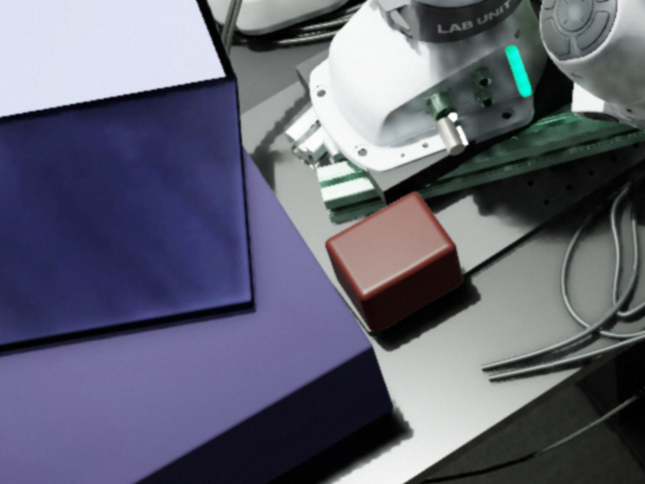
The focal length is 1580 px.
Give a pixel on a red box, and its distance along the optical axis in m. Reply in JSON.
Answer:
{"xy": [391, 281], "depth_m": 1.340}

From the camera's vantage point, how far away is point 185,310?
4.244ft

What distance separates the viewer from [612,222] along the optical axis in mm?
1403

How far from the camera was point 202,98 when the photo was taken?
1.40 m

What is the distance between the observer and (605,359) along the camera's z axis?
1362mm

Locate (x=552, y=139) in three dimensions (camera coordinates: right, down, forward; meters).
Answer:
(0.207, -0.092, 1.417)

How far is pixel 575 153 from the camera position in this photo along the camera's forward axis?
1438mm

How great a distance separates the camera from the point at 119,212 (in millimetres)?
1356

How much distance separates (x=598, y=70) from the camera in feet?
3.72

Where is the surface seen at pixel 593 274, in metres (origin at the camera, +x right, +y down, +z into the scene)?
(0.241, 0.029, 1.394)

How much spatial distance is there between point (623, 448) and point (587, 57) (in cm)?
130.3

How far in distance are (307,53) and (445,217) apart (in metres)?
0.25

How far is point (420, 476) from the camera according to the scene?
1.33 m

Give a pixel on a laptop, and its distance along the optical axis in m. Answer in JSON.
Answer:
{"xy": [82, 73], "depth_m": 1.391}
